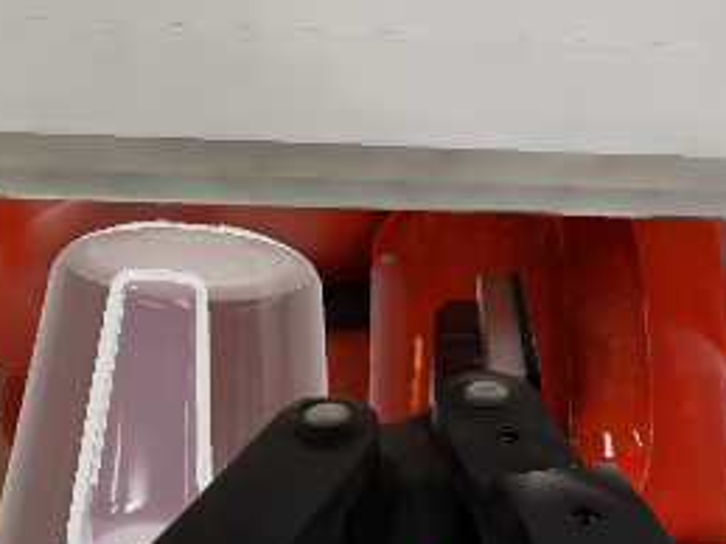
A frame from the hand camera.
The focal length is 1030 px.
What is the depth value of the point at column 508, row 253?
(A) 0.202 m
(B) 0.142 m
(A)
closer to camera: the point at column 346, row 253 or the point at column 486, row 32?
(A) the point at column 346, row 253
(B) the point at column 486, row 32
(B)
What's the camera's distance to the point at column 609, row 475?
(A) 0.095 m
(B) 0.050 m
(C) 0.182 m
(A)
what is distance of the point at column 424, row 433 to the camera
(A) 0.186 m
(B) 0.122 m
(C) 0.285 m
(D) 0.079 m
(B)
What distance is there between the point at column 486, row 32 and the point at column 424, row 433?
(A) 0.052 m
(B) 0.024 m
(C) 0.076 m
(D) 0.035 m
(A)
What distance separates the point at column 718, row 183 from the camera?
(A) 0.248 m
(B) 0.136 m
(B)
